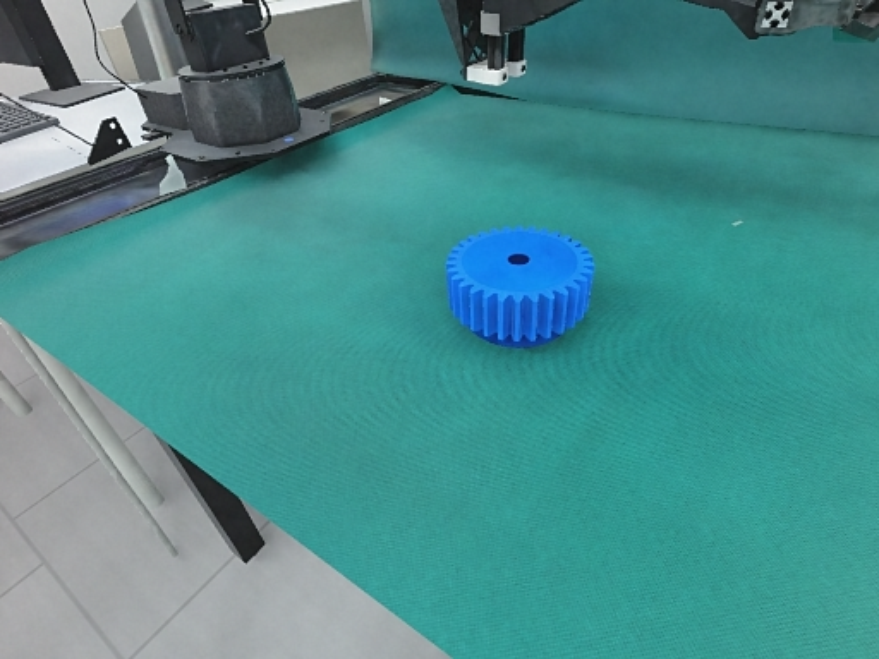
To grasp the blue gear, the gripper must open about 8.9 cm.
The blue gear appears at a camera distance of 30.5 cm.
